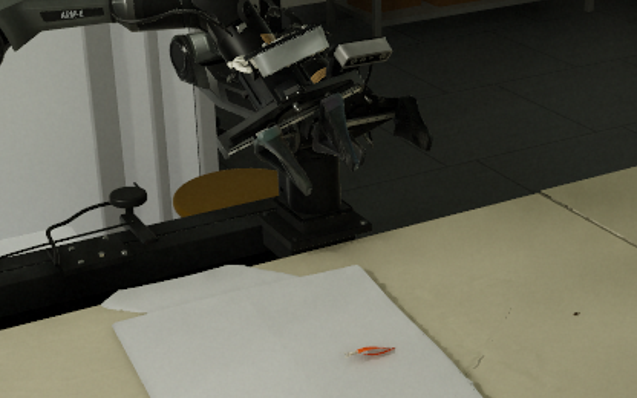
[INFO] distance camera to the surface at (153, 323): 1.51 m.
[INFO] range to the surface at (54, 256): 1.66 m.
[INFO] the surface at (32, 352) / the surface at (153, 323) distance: 0.14 m.
